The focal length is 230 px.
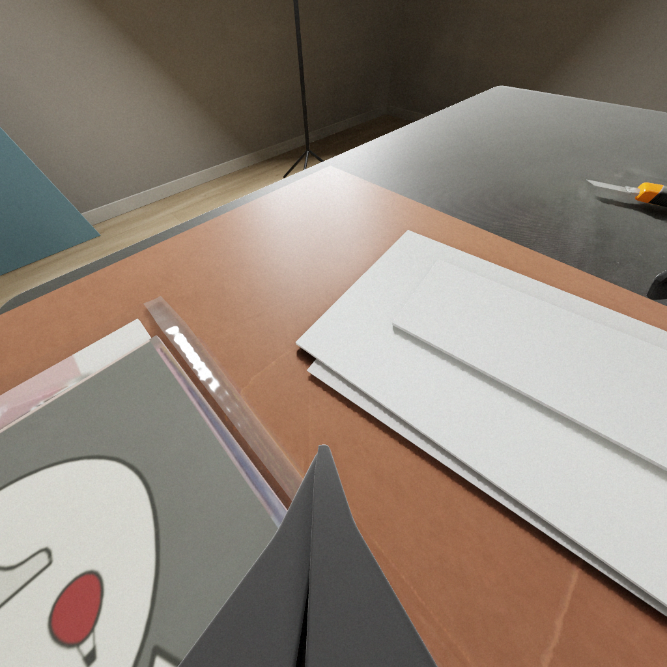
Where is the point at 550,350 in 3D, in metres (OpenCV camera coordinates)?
(0.172, 0.014, 0.183)

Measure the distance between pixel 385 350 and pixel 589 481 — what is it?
0.143 m

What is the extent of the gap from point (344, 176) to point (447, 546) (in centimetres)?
44.7

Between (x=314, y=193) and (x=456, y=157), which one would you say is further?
(x=456, y=157)

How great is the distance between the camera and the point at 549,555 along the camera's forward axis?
12.6cm

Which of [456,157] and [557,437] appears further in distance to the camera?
[456,157]

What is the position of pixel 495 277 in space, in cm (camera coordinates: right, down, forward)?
(16.4, -5.6, 23.5)

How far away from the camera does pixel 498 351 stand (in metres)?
0.183

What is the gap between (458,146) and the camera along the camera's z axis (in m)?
0.448

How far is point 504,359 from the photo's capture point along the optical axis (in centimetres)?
18.0

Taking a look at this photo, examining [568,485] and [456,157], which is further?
[456,157]

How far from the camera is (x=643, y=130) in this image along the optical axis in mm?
487

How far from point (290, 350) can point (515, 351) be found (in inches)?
7.13

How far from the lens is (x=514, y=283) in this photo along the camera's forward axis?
0.230m

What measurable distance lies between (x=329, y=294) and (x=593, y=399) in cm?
21.6

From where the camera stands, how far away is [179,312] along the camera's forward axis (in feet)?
0.725

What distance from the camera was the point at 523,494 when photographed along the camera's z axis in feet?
0.446
